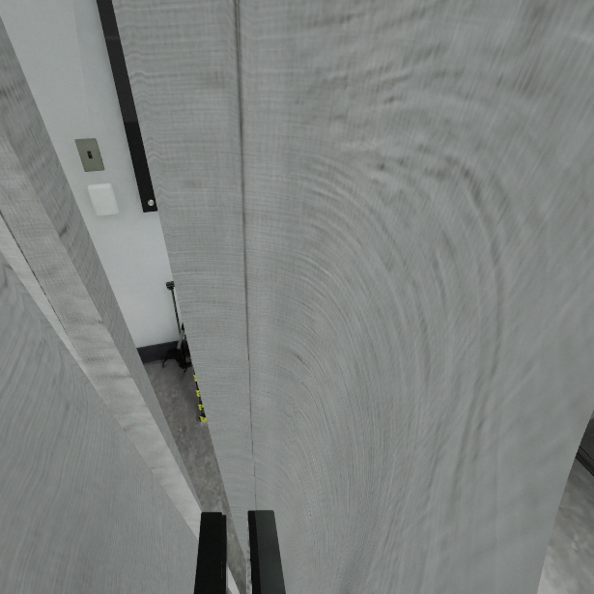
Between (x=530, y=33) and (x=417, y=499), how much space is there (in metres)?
0.052

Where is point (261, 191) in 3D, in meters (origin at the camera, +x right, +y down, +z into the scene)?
(-0.017, -0.040, 0.114)

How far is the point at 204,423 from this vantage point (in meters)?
1.550

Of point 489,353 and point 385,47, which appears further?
point 385,47

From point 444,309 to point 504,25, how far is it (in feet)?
0.123

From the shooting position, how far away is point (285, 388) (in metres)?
0.201

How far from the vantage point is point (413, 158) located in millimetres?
69

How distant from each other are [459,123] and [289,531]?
1.438 ft

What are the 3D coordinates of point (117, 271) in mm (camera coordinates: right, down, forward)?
(-833, -121, 1248)

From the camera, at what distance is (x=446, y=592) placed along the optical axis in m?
0.021

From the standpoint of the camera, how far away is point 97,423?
0.295 feet

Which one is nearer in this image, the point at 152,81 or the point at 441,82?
the point at 441,82

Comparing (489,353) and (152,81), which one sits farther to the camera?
(152,81)

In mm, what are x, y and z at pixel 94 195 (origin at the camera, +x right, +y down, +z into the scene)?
(-761, -376, 978)

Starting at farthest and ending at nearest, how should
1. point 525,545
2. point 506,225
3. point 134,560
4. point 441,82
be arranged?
point 134,560, point 441,82, point 506,225, point 525,545

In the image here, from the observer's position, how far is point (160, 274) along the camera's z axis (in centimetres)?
135.1

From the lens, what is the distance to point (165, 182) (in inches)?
4.32

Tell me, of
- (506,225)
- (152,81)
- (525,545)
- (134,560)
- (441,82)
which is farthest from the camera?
(134,560)

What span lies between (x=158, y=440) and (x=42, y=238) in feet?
0.592

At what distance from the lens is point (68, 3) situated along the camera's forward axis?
66.2 centimetres

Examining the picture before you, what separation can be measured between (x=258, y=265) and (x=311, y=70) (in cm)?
7.5

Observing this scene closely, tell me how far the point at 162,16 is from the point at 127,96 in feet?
3.476

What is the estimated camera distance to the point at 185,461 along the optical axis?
1.414 m
